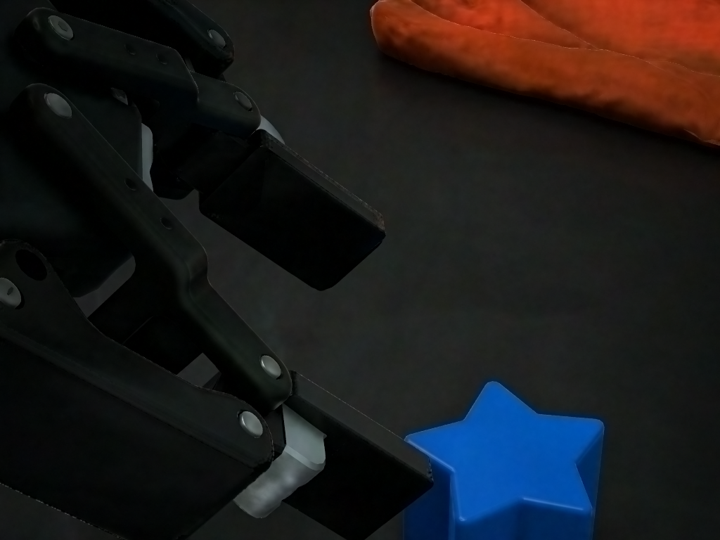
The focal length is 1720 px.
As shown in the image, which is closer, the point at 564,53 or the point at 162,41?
the point at 162,41

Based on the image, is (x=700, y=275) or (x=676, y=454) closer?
(x=676, y=454)

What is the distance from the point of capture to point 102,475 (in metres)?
0.267

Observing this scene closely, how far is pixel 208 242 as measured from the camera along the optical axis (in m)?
0.493

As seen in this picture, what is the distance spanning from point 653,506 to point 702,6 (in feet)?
0.648

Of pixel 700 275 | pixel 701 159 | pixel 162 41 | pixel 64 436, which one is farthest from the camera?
pixel 701 159

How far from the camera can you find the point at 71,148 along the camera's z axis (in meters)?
0.286

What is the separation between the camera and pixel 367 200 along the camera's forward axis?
508mm

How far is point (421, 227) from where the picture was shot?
1.632 feet

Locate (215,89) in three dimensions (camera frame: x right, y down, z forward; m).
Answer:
(-0.030, -0.037, 0.351)

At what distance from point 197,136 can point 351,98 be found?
0.198 m

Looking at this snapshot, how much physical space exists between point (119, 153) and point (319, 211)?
69 millimetres

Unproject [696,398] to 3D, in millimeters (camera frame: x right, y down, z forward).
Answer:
(86, 33, 441)

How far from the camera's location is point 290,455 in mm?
292

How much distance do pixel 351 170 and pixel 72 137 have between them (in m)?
0.237

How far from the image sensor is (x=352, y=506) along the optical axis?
0.319m

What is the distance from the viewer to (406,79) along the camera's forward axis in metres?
0.559

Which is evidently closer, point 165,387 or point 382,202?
point 165,387

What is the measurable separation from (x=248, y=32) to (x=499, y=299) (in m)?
0.161

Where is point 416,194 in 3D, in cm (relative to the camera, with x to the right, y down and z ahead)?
(1.7, -2.2, 51.0)

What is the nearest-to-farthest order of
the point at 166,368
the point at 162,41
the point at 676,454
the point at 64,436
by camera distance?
the point at 64,436 → the point at 166,368 → the point at 162,41 → the point at 676,454

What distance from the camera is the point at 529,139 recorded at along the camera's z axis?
531 millimetres

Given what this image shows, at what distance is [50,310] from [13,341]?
0.011m
